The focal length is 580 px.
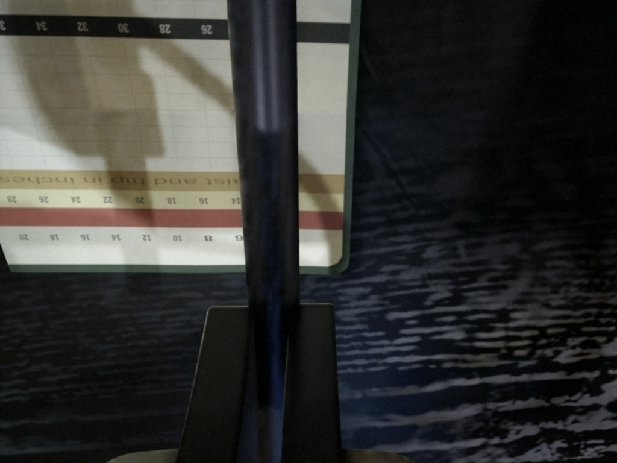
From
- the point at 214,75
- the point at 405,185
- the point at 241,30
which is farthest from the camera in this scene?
the point at 405,185

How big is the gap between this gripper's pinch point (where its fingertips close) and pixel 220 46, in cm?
7.1

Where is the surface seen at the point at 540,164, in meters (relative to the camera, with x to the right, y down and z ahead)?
(0.060, -0.018, 0.150)

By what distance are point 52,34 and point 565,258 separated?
0.146 m

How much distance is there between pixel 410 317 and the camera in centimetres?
17.8

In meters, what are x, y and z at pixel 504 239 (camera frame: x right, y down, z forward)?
(0.055, 0.002, 0.163)

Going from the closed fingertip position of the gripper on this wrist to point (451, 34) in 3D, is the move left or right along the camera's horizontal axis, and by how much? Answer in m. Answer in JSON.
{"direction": "right", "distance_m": 0.038}

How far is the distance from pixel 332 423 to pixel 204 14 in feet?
0.304

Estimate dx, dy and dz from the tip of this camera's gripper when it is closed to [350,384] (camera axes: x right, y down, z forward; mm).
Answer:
(20, 31, 95)

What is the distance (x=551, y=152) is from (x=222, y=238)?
0.090 meters

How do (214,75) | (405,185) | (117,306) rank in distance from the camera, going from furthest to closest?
(117,306) → (405,185) → (214,75)

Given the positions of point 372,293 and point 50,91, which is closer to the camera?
point 50,91

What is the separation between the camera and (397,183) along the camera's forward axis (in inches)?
6.04

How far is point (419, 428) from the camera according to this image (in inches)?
8.06

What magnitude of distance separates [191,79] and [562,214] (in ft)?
0.343

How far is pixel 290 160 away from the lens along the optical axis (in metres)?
0.076

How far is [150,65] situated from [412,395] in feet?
0.439

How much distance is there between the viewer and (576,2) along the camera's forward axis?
0.424 ft

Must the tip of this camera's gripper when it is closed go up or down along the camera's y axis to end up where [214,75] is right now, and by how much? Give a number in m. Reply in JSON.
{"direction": "up", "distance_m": 0.056}

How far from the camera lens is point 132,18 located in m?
0.127

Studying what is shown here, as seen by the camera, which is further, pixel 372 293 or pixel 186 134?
pixel 372 293

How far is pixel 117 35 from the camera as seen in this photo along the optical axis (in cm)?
12.9

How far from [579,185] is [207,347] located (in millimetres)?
116

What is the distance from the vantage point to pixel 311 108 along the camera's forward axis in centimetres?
13.7

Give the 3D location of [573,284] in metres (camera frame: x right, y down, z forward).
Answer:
(0.079, 0.016, 0.171)

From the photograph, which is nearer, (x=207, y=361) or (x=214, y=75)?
(x=207, y=361)

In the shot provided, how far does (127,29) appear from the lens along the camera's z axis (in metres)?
0.128
